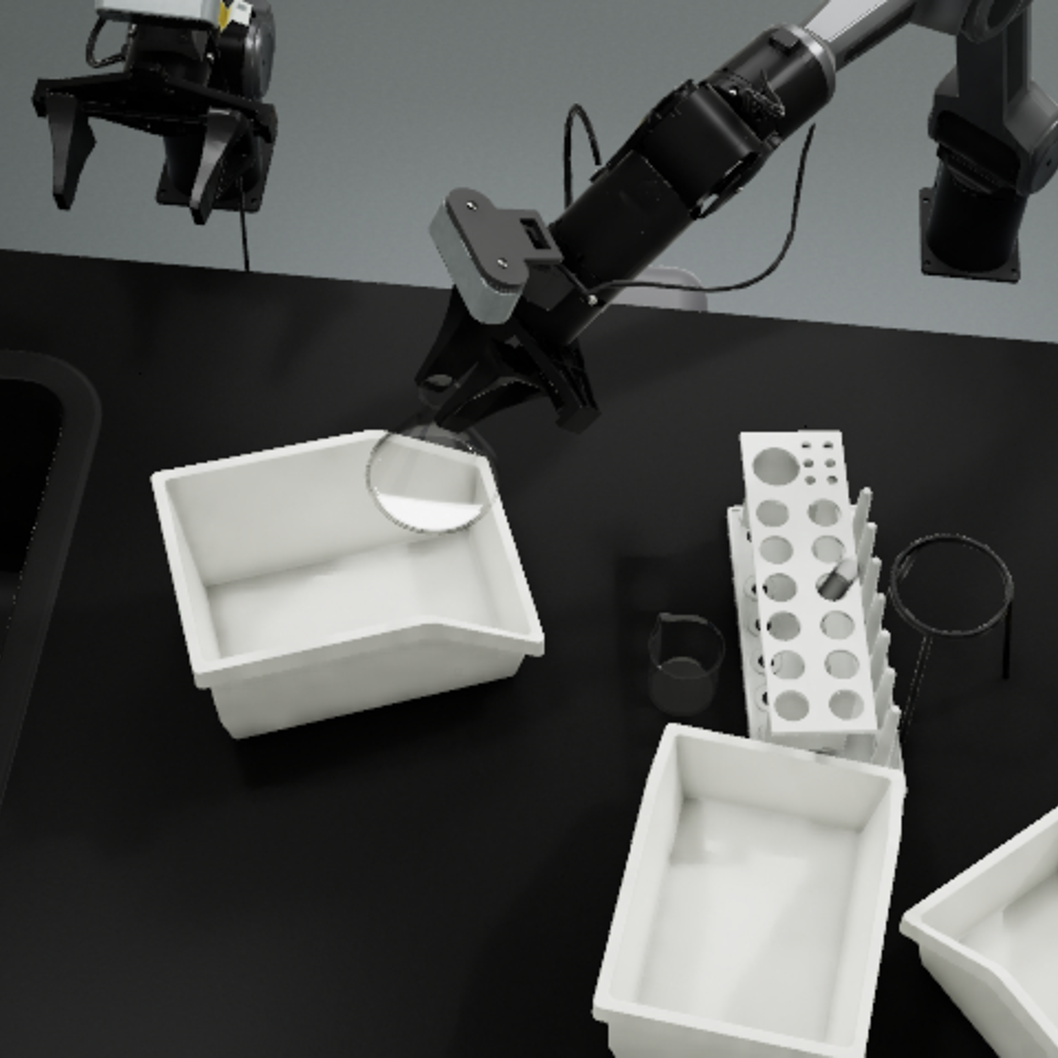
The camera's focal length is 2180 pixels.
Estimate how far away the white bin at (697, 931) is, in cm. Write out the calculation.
Real span ≈ 15.6 cm
Edge pixels: (621, 885), (883, 937)
Apparent span = sqrt((883 - 621)^2 + (937 - 885)^2) = 267 px
Depth = focal length * real span / apparent span = 2180 * 15.6 / 267 = 127.4 cm
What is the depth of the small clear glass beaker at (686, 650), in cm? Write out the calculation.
Real span ≈ 6.9 cm
Edge pixels: (686, 615), (686, 716)
Apparent span = 716 - 615 = 101 px
Depth = focal length * real span / apparent span = 2180 * 6.9 / 101 = 148.9 cm
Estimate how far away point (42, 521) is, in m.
1.516
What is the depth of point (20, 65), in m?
2.744
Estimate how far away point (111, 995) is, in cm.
133.0
